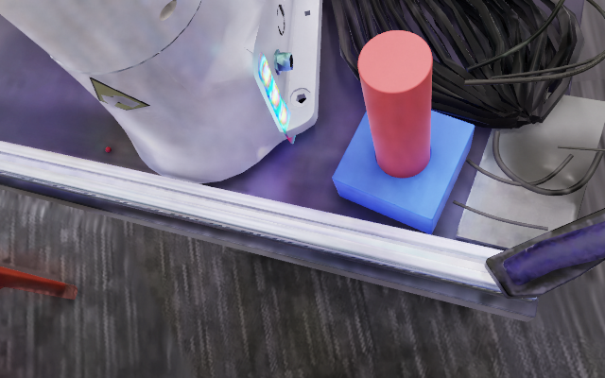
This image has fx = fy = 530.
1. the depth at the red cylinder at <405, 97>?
10.4 inches
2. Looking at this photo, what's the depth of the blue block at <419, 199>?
14.0 inches
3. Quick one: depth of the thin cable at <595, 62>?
13.3 inches
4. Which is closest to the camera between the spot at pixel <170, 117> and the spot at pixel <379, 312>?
the spot at pixel <170, 117>
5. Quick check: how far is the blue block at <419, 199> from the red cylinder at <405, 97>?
4.2 inches
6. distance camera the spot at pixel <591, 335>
44.0 inches
